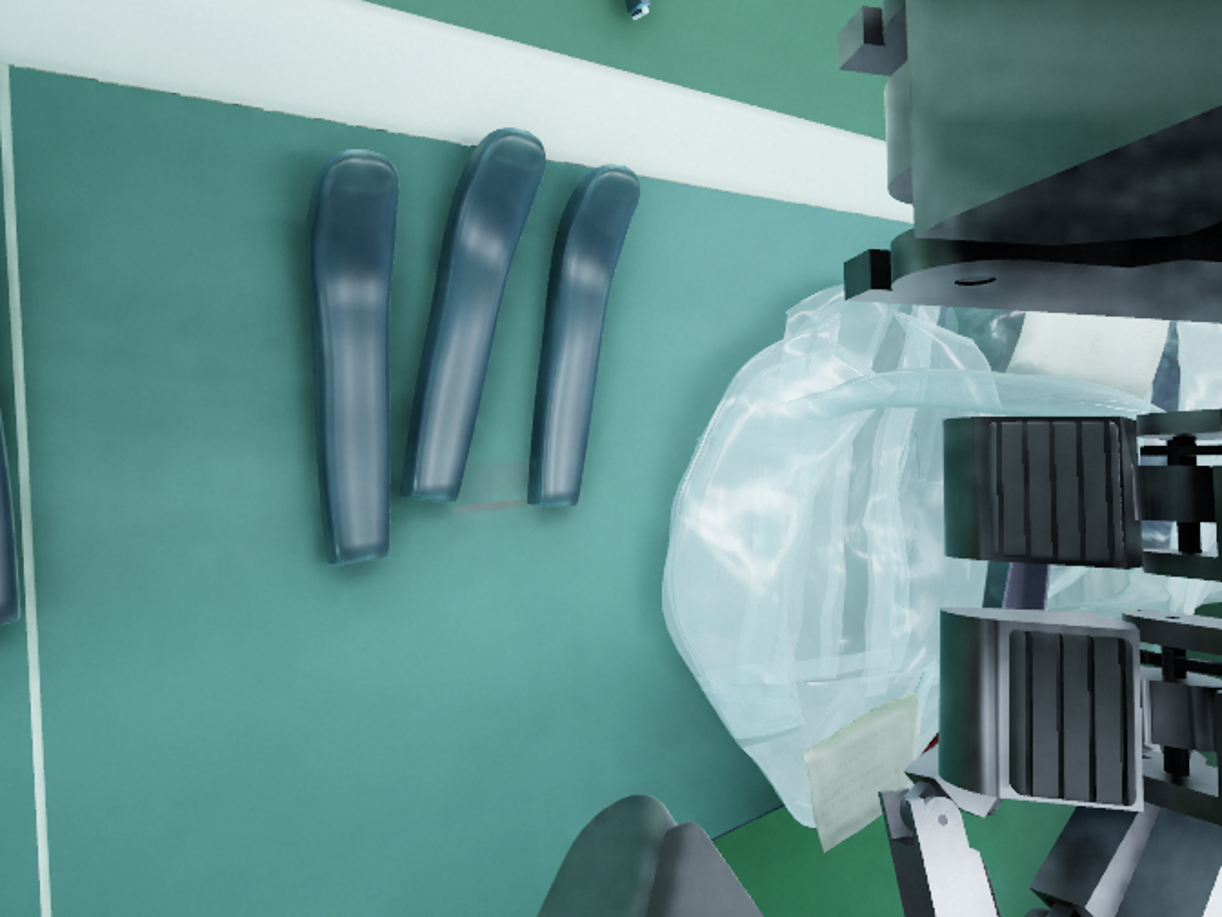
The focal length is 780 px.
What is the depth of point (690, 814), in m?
0.353
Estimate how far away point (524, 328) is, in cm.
29.4
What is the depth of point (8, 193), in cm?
20.4
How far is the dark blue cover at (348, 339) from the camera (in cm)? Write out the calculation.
Real size ≈ 12.7 cm
Edges: (342, 563), (354, 149)
Size in the image = √((354 − 342)² + (563 − 149)²) = 414 px
Depth = focal length × real size ÷ size in the image = 780 × 12.7 ÷ 414 = 23.9 cm
